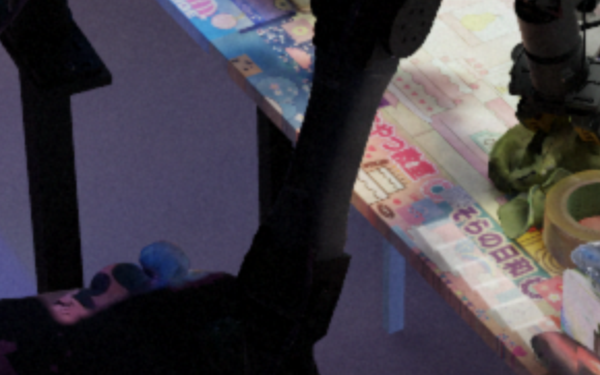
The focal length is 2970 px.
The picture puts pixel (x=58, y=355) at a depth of 3.13 m.
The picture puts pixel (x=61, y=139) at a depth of 3.23 m.
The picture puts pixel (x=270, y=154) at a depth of 3.42 m.
